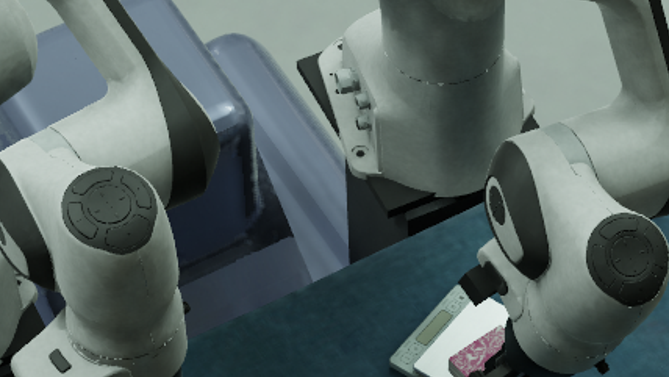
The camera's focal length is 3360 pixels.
**Question:** I'd like to know the distance between the spot at pixel (444, 257) and the spot at pixel (618, 376).
A: 0.2 feet
B: 0.7 feet
C: 0.4 feet
**Answer:** B

**Question:** Camera distance of the spot at pixel (444, 257)?
A: 10.0 feet
B: 20.4 feet
**Answer:** A

**Question:** depth from camera for the spot at pixel (646, 158)
A: 28.3 feet
B: 8.7 feet
C: 15.7 feet
**Answer:** B

**Question:** Between the spot at pixel (216, 204) and the spot at pixel (588, 330), which is further from where the shot was taken?
A: the spot at pixel (588, 330)
B: the spot at pixel (216, 204)
**Answer:** B

**Question:** The spot at pixel (618, 376) or the spot at pixel (88, 2): which one is nearer the camera?
A: the spot at pixel (88, 2)
B: the spot at pixel (618, 376)
**Answer:** A

